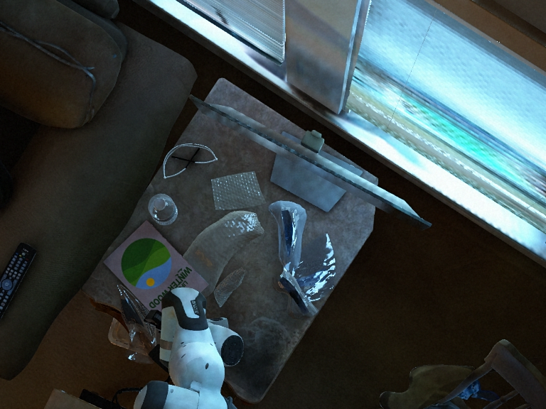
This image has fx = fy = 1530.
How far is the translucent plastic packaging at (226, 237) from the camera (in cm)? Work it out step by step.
Actual size ≈ 19.9 cm
Edge pixels: (197, 272), (250, 211)
Size in pixels = √((250 - 197)² + (272 - 211)²) = 81 px
Depth = focal length · actual size / size in pixels = 1530 · 19.9 / 81 = 375.9 cm
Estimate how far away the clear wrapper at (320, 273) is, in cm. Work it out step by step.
Actual size ≈ 12.5 cm
Edge pixels: (304, 247), (330, 289)
Size in pixels = √((330 - 304)² + (289 - 247)²) = 49 px
Depth = focal length · actual size / size in pixels = 1530 · 12.5 / 49 = 390.3 cm
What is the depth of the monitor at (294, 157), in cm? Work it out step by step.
Actual size ≈ 63.2 cm
Edge pixels: (189, 98), (424, 229)
Size in pixels = √((424 - 189)² + (229 - 98)²) = 269 px
Depth = focal length · actual size / size in pixels = 1530 · 63.2 / 269 = 359.5 cm
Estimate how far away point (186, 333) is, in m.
3.18
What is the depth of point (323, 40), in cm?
325.0
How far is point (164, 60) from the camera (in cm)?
376.6
